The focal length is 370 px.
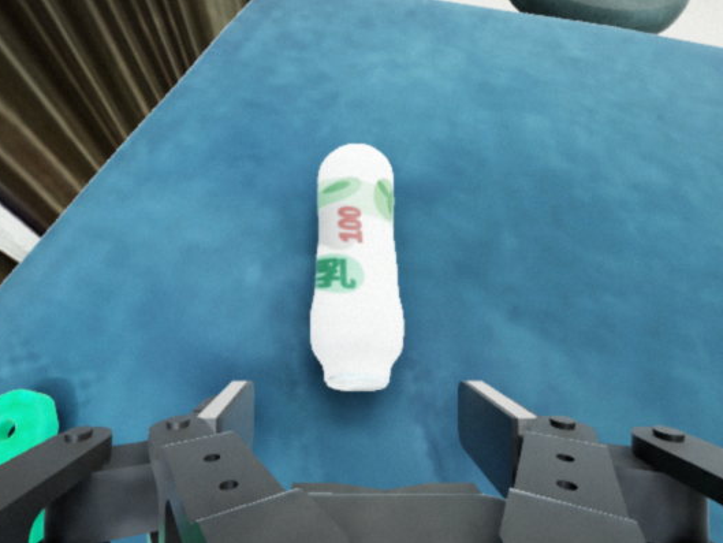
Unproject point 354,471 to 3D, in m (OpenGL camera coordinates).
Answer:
(-0.004, -0.074, -0.138)

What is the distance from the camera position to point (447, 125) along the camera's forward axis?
23.5cm

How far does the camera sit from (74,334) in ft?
0.50

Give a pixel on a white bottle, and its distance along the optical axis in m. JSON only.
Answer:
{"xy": [351, 324], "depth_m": 0.126}

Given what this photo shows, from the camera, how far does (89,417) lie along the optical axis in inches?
5.40

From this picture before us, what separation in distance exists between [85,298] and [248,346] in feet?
0.27

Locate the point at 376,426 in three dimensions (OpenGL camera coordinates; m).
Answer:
(0.005, -0.061, -0.147)

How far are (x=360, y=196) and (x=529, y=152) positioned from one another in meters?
0.13

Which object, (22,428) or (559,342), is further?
(559,342)

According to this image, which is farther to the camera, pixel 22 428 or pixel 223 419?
pixel 22 428

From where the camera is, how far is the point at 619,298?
0.18 metres

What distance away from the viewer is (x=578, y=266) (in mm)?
191

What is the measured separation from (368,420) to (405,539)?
10.2cm

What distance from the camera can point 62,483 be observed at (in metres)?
0.06

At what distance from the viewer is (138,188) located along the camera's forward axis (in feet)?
0.64

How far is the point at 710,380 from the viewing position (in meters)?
0.17

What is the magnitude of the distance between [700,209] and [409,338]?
0.583 ft

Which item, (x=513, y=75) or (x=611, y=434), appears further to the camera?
(x=513, y=75)
